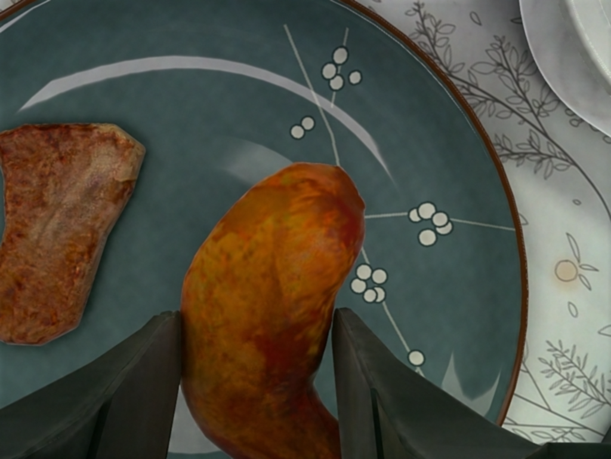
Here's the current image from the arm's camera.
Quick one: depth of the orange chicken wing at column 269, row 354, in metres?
approx. 0.135 m

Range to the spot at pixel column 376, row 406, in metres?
approx. 0.091 m

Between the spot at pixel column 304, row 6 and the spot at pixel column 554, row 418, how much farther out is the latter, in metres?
approx. 0.032 m

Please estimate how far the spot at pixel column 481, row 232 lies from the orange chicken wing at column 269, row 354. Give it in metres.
approx. 0.100 m

